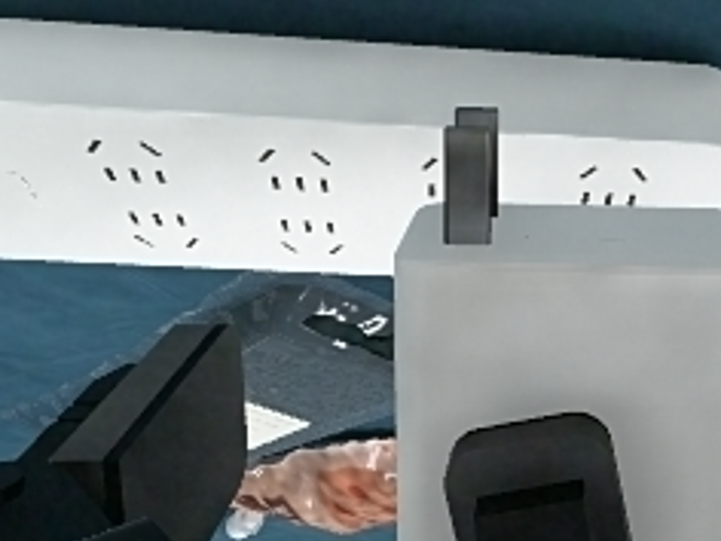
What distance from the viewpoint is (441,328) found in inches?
6.00

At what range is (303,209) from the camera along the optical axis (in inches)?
13.34

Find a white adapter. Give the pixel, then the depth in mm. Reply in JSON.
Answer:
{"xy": [603, 337], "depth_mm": 149}

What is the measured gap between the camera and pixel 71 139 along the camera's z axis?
1.036ft

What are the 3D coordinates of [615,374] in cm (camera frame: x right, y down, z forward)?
(3.4, 1.4, 15.0)

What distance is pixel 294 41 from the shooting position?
1.010 feet

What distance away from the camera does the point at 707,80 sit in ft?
0.960

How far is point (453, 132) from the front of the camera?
151 mm

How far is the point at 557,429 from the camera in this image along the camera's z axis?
14.9 centimetres

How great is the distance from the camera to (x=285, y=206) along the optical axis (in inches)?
13.31
